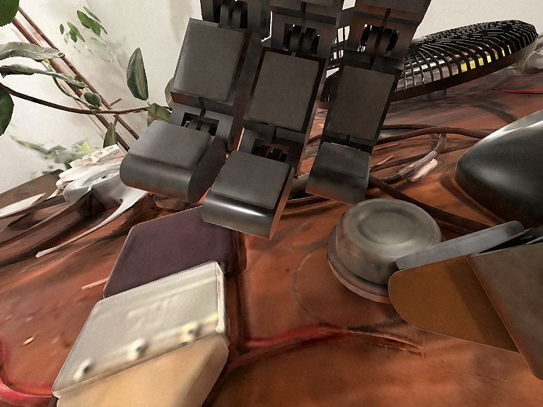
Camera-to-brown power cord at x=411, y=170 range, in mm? 162 millimetres
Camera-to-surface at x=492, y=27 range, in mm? 281 millimetres
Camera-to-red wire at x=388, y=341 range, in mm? 80 millimetres
